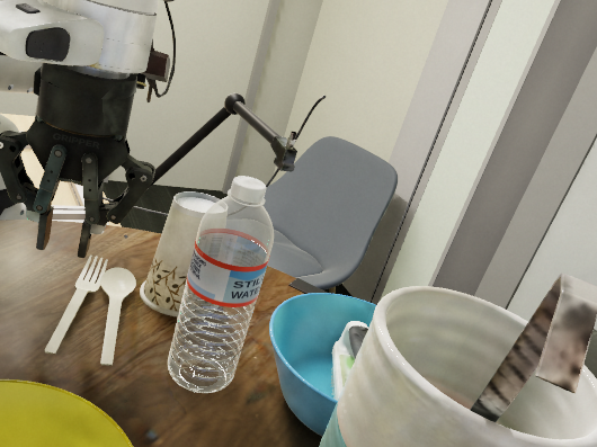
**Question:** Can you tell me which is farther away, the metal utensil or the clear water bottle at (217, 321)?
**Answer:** the clear water bottle

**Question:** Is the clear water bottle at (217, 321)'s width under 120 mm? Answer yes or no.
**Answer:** yes

